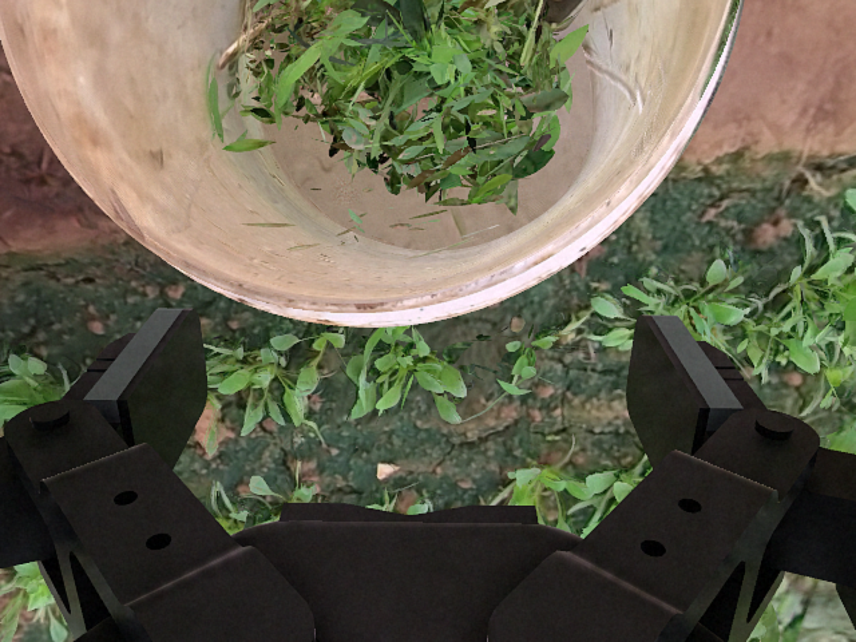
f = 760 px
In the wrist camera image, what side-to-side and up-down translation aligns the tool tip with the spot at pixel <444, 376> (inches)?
1 inch to the right, then 9 inches down
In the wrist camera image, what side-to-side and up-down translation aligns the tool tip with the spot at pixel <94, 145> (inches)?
5 inches to the left, then 0 inches up
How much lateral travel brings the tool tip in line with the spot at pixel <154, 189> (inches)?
4 inches to the left
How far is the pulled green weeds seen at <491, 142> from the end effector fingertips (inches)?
13 inches
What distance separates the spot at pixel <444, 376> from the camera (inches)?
24 inches
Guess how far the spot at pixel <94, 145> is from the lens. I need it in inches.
12 inches
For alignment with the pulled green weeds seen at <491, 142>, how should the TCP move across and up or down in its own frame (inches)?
2 inches to the right, then 1 inch down
